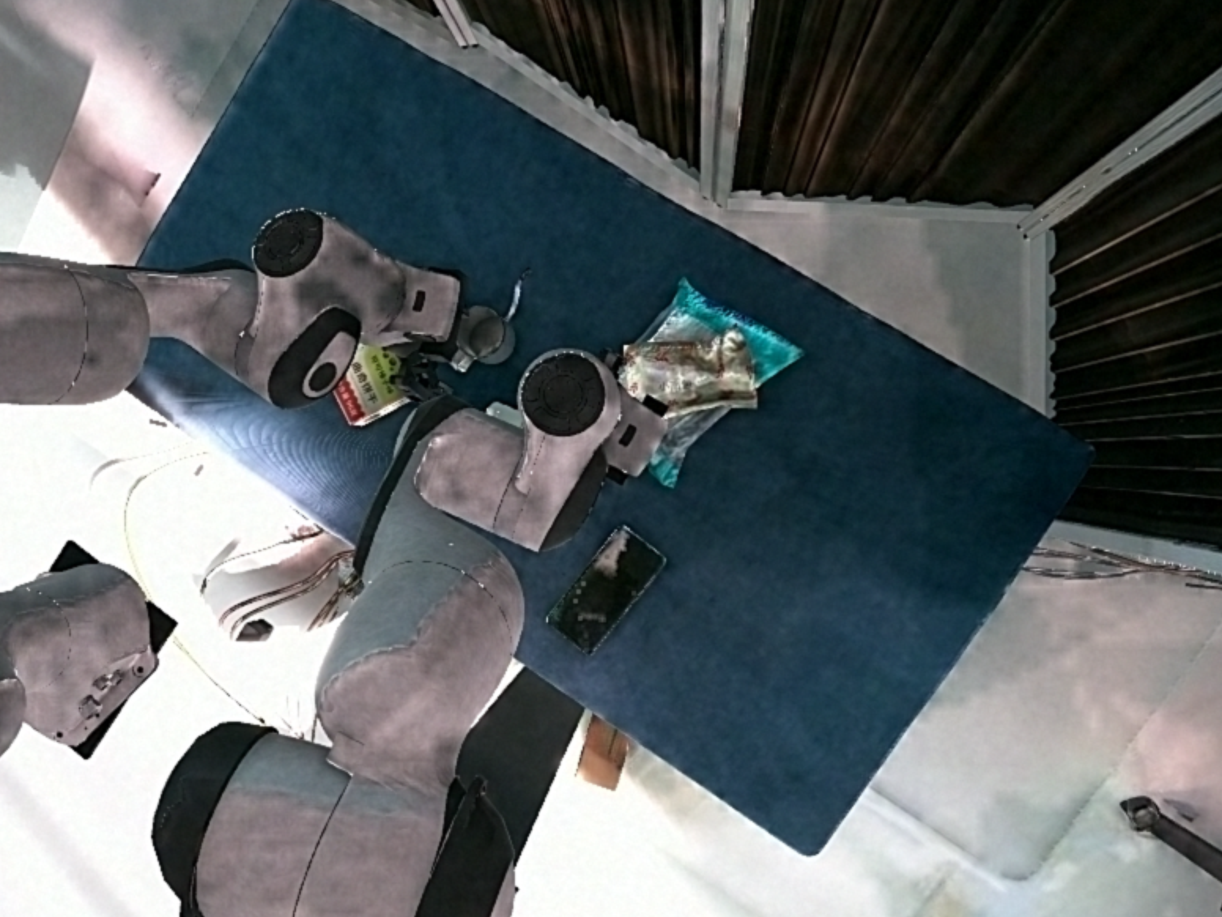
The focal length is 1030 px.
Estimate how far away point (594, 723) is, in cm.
203.8
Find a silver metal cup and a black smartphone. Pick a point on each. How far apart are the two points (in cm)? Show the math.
Silver metal cup: pixel (492, 342), depth ≈ 135.6 cm
Black smartphone: pixel (621, 553), depth ≈ 131.6 cm
Offset across the image ≈ 32.0 cm
Depth offset = 135.6 - 131.6 = 4.0 cm
Distance = √(offset across the image² + depth offset²) = √(32.0² + 4.0²) = 32.2 cm
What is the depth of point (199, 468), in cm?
224.6
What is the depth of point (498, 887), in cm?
57.2
